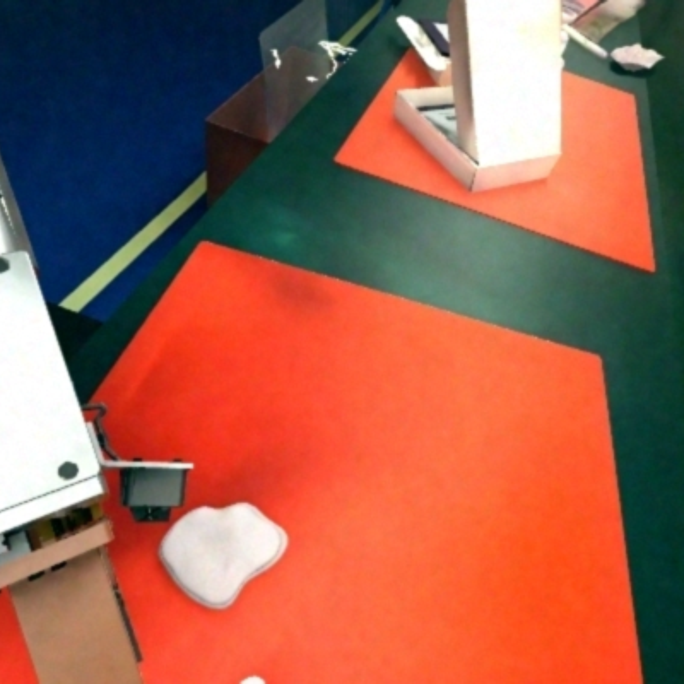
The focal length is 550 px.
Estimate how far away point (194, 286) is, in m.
0.447
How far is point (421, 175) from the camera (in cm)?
62.7
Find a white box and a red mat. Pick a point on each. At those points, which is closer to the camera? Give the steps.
White box: at (495, 79), depth ≈ 58.6 cm
Red mat: at (580, 207), depth ≈ 65.3 cm
Comparison: 58.6 < 65.3
Closer: white box
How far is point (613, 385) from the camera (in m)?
0.476
